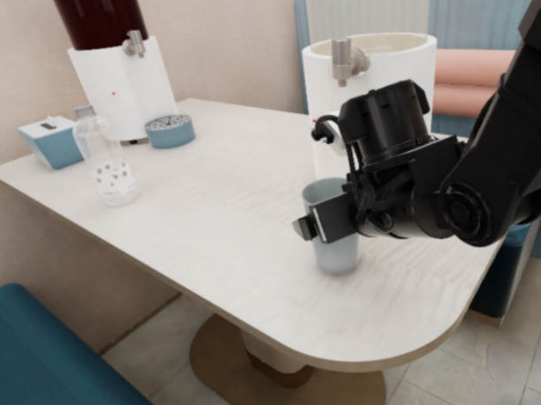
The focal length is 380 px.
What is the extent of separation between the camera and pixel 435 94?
1409 mm

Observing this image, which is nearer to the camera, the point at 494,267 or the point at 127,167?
the point at 127,167

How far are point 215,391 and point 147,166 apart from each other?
736 mm

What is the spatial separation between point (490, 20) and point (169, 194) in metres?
1.180

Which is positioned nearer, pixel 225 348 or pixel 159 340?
pixel 225 348

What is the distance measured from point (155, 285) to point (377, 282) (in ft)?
4.019

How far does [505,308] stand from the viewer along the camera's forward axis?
112.7cm

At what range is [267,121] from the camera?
3.554 ft

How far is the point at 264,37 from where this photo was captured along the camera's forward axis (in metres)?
1.630

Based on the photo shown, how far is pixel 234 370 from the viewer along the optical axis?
124.4 centimetres

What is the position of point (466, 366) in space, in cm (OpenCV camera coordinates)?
(61.4, 51.3, 108.5)

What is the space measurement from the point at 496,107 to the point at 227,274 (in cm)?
42.0

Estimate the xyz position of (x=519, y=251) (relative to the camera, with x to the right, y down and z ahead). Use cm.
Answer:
(69.2, 13.6, 96.2)

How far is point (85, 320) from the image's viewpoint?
1.353 meters

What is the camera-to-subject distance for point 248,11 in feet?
5.061

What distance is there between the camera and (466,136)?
4.642 feet

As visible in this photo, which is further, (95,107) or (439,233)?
(95,107)
